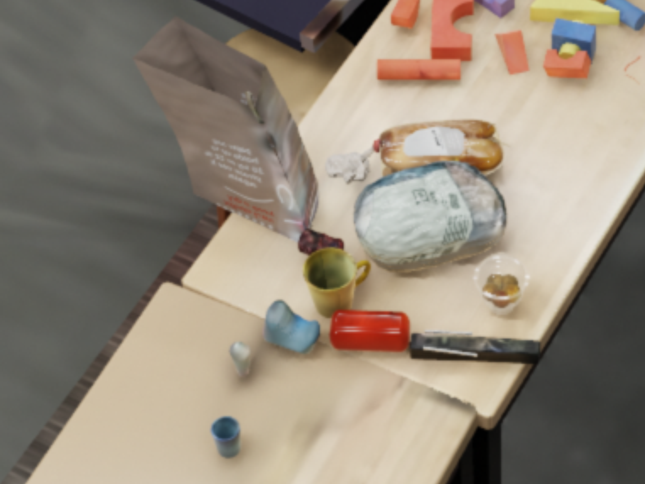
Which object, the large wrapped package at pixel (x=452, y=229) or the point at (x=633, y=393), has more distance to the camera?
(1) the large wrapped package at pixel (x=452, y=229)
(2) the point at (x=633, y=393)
(2)
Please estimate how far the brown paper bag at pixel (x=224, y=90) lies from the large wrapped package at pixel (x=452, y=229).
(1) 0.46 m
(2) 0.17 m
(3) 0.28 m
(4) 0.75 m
(1)
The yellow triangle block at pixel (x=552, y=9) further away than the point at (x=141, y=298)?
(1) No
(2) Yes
(1)
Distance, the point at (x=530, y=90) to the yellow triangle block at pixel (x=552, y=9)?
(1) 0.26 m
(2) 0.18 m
(2)
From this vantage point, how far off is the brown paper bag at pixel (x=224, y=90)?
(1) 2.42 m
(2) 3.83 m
(2)
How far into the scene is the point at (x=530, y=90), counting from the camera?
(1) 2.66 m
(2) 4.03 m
(2)
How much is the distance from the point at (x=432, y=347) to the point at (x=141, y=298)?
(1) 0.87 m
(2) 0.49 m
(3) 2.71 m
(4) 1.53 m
(4)
